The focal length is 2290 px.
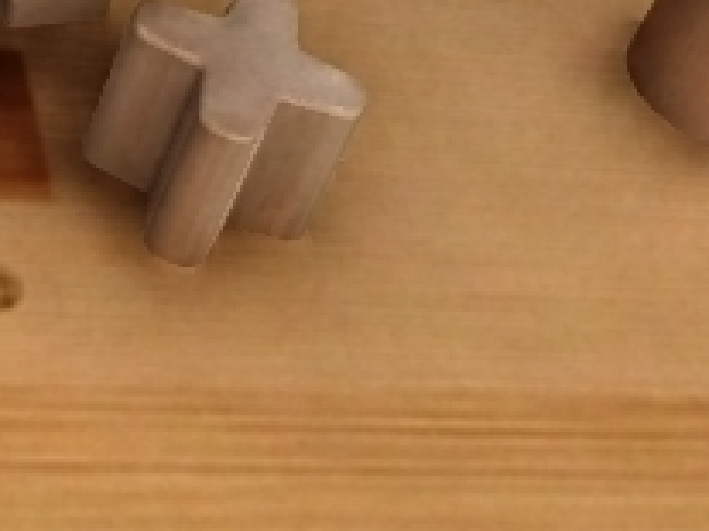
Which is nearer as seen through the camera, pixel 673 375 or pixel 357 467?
pixel 357 467

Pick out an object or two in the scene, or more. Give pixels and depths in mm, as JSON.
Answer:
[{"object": "plain wooden cylinder", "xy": [693, 80], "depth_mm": 346}]

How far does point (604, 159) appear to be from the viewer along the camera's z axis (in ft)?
1.117

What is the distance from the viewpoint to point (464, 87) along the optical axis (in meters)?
0.341

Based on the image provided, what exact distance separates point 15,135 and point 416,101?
6.4 cm

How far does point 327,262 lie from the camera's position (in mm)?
305

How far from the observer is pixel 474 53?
0.347 meters

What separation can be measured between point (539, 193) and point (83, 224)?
0.071 meters

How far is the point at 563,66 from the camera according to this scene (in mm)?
353

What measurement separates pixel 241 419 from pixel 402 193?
2.07 inches

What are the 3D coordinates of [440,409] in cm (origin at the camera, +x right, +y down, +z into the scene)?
(1.1, 1.8, 29.4)

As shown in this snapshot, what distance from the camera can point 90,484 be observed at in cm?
26.6

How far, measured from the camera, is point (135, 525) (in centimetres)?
26.4

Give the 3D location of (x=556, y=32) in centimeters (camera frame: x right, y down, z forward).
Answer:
(3.1, -3.6, 35.8)

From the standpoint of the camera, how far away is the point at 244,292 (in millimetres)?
296
